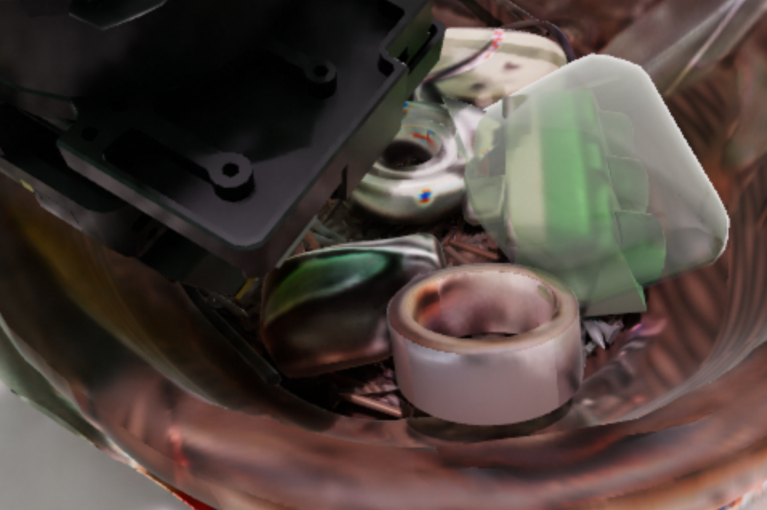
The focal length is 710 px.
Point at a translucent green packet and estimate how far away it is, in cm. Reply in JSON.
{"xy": [621, 167], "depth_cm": 17.0}
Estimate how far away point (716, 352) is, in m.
0.155
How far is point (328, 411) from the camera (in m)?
0.179
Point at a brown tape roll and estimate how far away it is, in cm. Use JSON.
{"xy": [458, 302], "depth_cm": 17.7}
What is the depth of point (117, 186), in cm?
10.1
